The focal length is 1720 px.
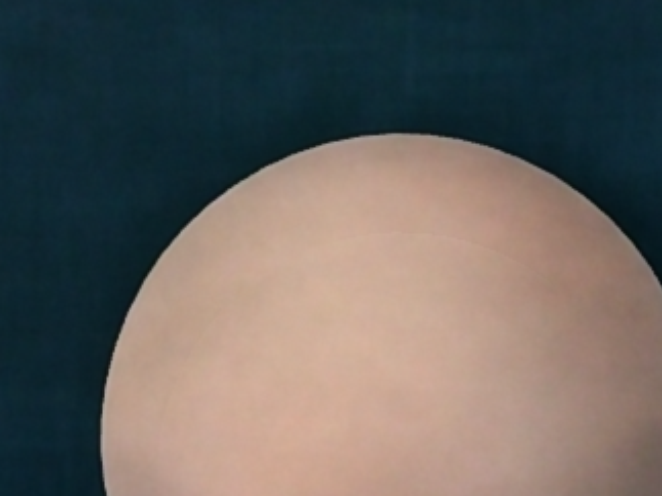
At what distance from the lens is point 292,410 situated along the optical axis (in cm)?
15.0

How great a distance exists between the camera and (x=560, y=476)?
15.1 centimetres

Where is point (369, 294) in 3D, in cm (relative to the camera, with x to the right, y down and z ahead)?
(0.3, 0.4, 15.2)

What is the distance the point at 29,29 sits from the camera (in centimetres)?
20.5

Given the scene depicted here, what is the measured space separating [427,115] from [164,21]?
0.03 metres

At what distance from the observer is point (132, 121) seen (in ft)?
0.68

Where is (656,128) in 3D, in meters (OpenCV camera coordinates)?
(0.039, -0.014, 0.203)

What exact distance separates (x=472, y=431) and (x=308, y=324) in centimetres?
1.7

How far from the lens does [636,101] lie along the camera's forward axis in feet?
0.67

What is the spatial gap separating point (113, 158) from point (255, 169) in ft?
0.06

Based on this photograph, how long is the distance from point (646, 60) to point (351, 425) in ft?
0.24

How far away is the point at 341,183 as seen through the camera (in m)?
0.16

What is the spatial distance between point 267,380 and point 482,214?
2.5 centimetres

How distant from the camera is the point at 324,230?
0.516ft

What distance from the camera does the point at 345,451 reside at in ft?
0.49

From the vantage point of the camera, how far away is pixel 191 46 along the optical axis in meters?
0.20

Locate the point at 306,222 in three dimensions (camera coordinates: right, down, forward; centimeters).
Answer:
(-0.2, -0.2, 15.9)

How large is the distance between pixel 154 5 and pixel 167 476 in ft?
0.23
